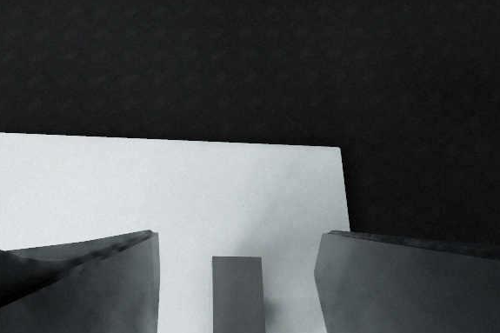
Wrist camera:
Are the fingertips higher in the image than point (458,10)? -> No.
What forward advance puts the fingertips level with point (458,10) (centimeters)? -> 15.1 centimeters.
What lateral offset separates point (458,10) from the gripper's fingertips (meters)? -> 0.103 meters to the right.
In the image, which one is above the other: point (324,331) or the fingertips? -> The fingertips.
